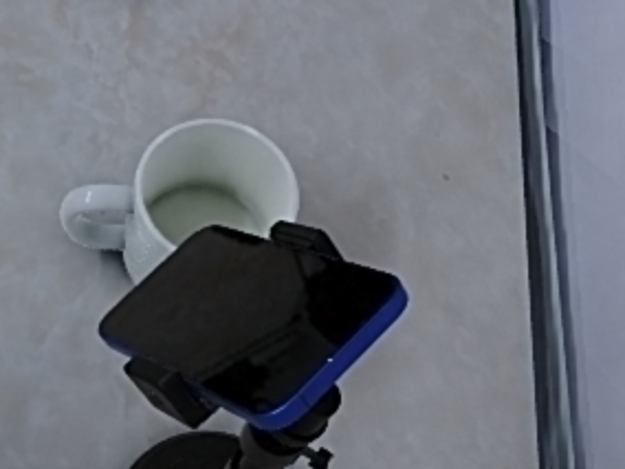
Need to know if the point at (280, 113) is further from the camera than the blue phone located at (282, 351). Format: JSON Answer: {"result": true}
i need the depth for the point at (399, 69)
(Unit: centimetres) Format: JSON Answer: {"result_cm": 86.9}
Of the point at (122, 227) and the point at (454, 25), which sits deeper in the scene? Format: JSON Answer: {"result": "point at (454, 25)"}
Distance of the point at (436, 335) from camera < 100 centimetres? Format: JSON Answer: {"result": true}
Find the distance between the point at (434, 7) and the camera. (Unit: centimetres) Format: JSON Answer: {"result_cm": 89.9}
